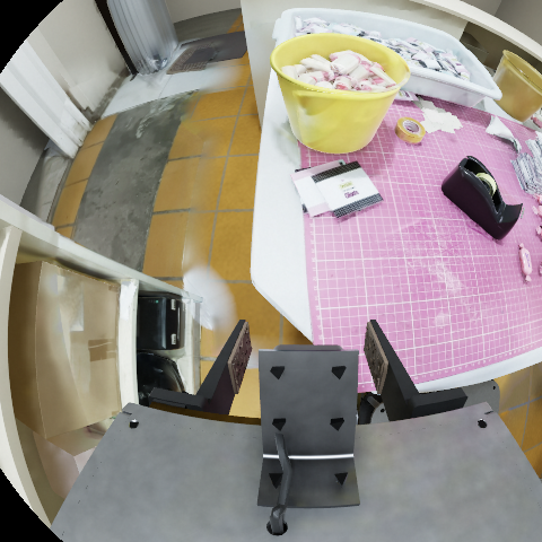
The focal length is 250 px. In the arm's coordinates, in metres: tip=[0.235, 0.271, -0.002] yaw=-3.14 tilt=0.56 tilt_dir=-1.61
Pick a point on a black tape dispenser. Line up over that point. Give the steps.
Black tape dispenser: pixel (479, 198)
Where the gripper would land: (305, 335)
Offset right in the image ≈ 0.213 m
Offset up in the image ≈ 0.151 m
Image right, in the arm's axes = (cos(yaw), sin(yaw)) = (cos(-3.14), sin(-3.14)) = (-1.000, -0.002)
Image up, in the arm's axes = (-sin(yaw), cos(yaw)) = (0.002, -1.000)
Move = offset right × image right + offset up × image up = 0.213 × (-1.000, -0.002) + 0.151 × (0.002, -1.000) = (-0.213, -0.151) m
Target = tip + move = (0.235, 0.271) + (-0.213, -0.151) = (0.022, 0.120) m
Distance to move = √((-0.213)² + (-0.151)²) = 0.261 m
Lined up already (within 0.02 m)? 0.261 ≥ 0.02, so no
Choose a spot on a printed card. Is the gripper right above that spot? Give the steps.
Printed card: pixel (335, 182)
Where the gripper would land: (305, 335)
Offset right in the image ≈ 0.036 m
Offset up in the image ≈ 0.176 m
Image right, in the arm's axes = (cos(yaw), sin(yaw)) = (cos(-3.14), sin(-3.14)) = (-1.000, -0.002)
Image up, in the arm's axes = (-sin(yaw), cos(yaw)) = (0.002, -1.000)
Move = offset right × image right + offset up × image up = 0.036 × (-1.000, -0.002) + 0.176 × (0.002, -1.000) = (-0.036, -0.176) m
Target = tip + move = (0.235, 0.271) + (-0.036, -0.176) = (0.199, 0.095) m
Distance to move = √((-0.036)² + (-0.176)²) = 0.180 m
Lined up (within 0.02 m)? 0.180 ≥ 0.02, so no
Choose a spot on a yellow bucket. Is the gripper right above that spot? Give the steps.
Yellow bucket: pixel (318, 107)
Where the gripper would land: (305, 335)
Offset right in the image ≈ 0.011 m
Offset up in the image ≈ 0.217 m
Image right, in the arm's axes = (cos(yaw), sin(yaw)) = (cos(-3.14), sin(-3.14)) = (-1.000, -0.002)
Image up, in the arm's axes = (-sin(yaw), cos(yaw)) = (0.002, -1.000)
Move = offset right × image right + offset up × image up = 0.011 × (-1.000, -0.002) + 0.217 × (0.002, -1.000) = (-0.011, -0.217) m
Target = tip + move = (0.235, 0.271) + (-0.011, -0.217) = (0.224, 0.054) m
Distance to move = √((-0.011)² + (-0.217)²) = 0.217 m
Lined up (within 0.02 m)? 0.217 ≥ 0.02, so no
